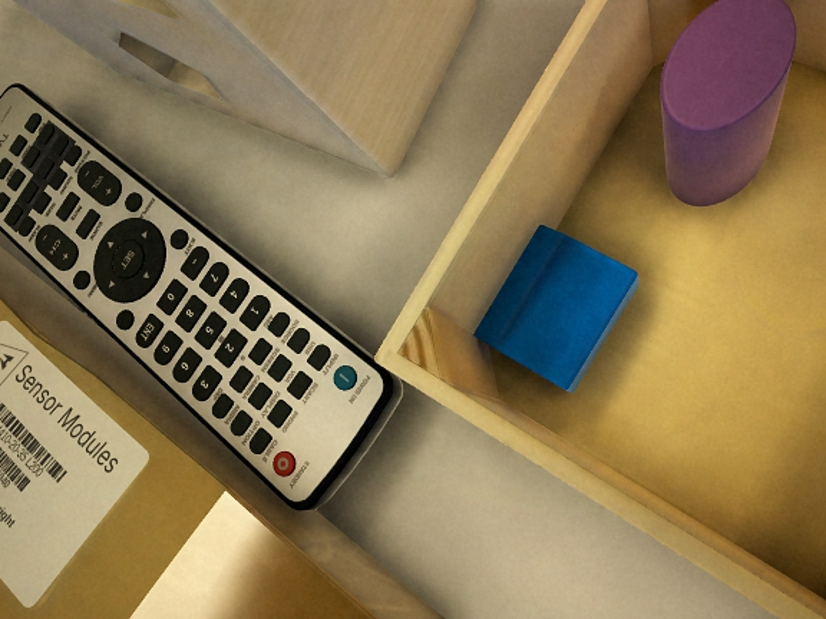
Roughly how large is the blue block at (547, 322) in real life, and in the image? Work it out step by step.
True size ≈ 3.6 cm
Edge pixels: (522, 365), (593, 247)
Size in the image = √((593 - 522)² + (365 - 247)²) = 138 px
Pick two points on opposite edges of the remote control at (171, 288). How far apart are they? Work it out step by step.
True size ≈ 5.0 cm
Edge pixels: (122, 348), (217, 234)
Size in the image = √((217 - 122)² + (348 - 234)²) = 148 px
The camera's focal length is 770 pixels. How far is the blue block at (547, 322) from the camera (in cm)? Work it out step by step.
Distance = focal length · true size / size in the image = 770 · 3.6 / 138 = 20.1 cm
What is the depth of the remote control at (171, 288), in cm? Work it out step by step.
Distance = focal length · true size / size in the image = 770 · 5.0 / 148 = 26.0 cm
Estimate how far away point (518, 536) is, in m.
0.219
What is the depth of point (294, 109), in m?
0.218
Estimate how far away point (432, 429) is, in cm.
23.4
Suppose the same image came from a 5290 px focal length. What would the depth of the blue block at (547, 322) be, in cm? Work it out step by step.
Distance = focal length · true size / size in the image = 5290 · 3.6 / 138 = 138.0 cm
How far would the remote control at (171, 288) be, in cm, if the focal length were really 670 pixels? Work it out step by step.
Distance = focal length · true size / size in the image = 670 · 5.0 / 148 = 22.6 cm
